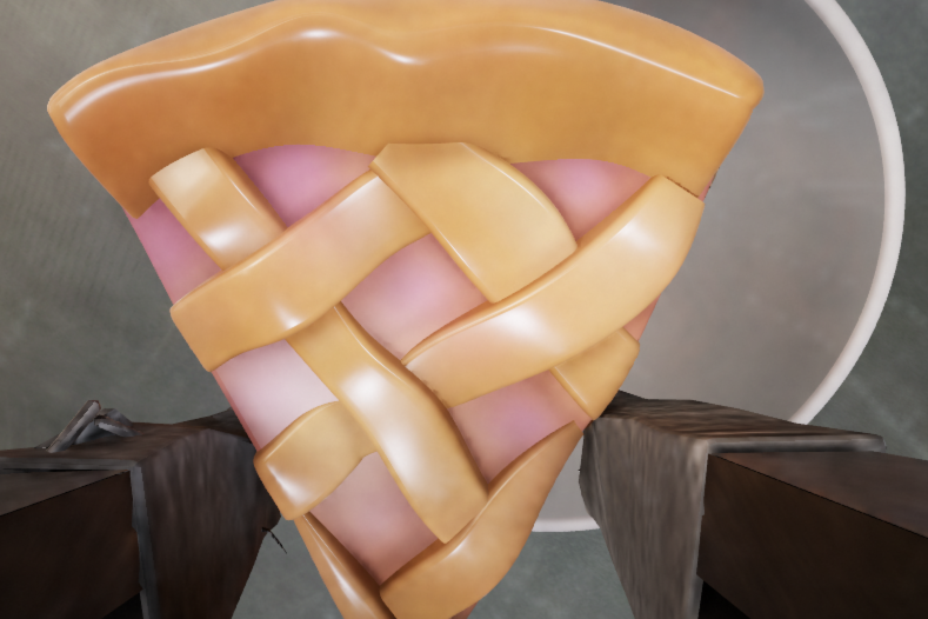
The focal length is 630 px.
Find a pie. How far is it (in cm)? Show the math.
Location: (546, 199)
Edge pixels: (215, 379), (751, 67)
Apparent size = √((751 − 215)² + (379 − 67)²) = 620 px
True size ≈ 5.2 cm
Depth = focal length × true size / apparent size = 630 × 5.2 / 620 = 5.3 cm
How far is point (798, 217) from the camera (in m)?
0.144
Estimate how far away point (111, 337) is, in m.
0.245
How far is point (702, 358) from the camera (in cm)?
16.3
